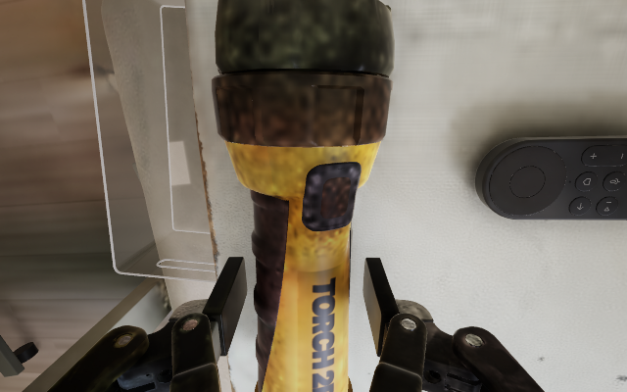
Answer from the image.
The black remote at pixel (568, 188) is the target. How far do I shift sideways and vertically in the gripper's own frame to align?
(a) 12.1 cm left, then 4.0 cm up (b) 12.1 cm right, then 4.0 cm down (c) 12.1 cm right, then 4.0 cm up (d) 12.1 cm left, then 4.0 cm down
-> c
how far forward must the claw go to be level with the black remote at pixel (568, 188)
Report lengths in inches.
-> 0.2 in.
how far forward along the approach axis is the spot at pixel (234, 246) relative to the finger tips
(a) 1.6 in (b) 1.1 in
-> b
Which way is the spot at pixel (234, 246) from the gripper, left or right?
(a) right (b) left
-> b
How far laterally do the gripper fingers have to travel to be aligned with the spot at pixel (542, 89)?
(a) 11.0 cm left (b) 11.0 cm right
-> b
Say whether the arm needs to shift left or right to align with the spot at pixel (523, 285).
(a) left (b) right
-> b
